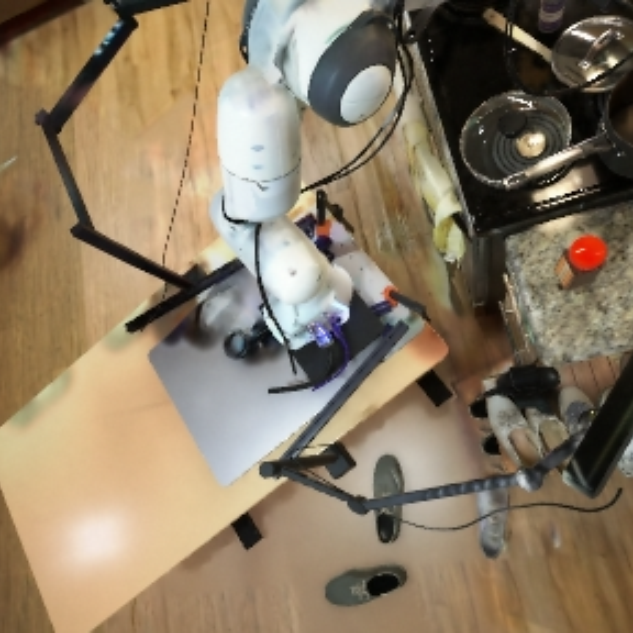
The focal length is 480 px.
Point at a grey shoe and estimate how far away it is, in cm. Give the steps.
Location: (365, 581)
Edges: (325, 593), (406, 576)
Apparent size = √((406 − 325)² + (593 − 576)²) = 83 px
Physical size ≈ 30.7 cm
Depth = focal length × physical size ÷ apparent size = 480 × 30.7 ÷ 83 = 177.5 cm
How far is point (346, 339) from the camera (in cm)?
108.9
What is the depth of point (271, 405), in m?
1.149
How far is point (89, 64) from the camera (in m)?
1.063
